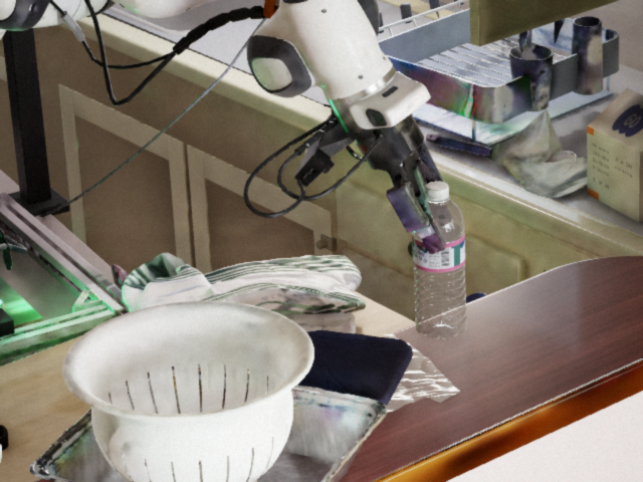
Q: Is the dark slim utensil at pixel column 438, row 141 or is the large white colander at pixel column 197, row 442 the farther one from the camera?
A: the dark slim utensil
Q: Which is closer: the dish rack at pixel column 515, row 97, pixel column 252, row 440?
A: pixel column 252, row 440
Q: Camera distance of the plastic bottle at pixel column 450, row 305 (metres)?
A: around 2.91 m
